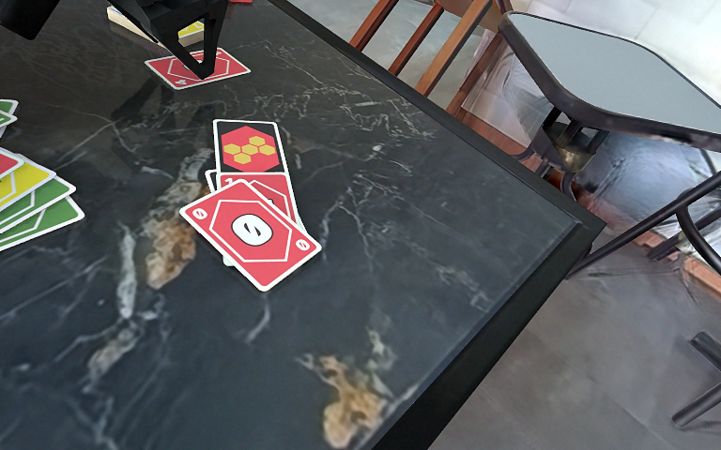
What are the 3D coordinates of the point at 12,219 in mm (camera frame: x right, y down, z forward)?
(-210, -3, 248)

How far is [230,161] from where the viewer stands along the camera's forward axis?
13.03 inches

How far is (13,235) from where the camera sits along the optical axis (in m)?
0.24

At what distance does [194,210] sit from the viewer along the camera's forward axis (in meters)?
0.28

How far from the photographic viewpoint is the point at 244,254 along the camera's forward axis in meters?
0.27

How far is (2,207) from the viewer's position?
0.25 m

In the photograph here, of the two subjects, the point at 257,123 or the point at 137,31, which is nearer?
the point at 257,123

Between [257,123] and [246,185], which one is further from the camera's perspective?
[257,123]

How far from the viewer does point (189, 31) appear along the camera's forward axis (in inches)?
17.27

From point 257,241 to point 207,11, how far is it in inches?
7.44

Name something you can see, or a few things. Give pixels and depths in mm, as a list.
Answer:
- green card (68, 214): 263 mm
- yellow card (26, 181): 267 mm
- red card (232, 216): 289 mm

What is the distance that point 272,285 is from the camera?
0.858 feet

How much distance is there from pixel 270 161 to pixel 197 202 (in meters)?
0.08

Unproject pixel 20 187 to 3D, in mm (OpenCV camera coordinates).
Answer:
(-218, -24, 263)

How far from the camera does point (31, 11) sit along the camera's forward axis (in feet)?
0.88

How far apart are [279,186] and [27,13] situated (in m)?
0.20
